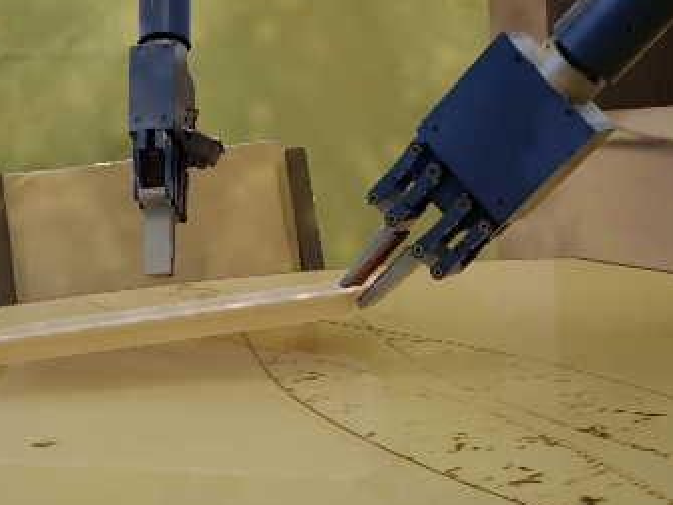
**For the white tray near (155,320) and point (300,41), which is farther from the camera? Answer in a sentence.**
Of the two, the white tray near (155,320) and point (300,41), the farther is point (300,41).

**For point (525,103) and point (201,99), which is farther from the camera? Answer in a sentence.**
Of the two, point (525,103) and point (201,99), the farther is point (201,99).

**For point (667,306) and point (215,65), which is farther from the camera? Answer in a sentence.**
Of the two, point (667,306) and point (215,65), the farther is point (215,65).

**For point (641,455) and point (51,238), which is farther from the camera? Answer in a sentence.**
Of the two, point (641,455) and point (51,238), the farther is point (51,238).

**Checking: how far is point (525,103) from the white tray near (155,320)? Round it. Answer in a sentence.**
A straight line from point (525,103) to the white tray near (155,320) would be 1 foot long.

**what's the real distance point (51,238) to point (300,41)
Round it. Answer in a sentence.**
From point (51,238) to point (300,41) it is 4 feet.

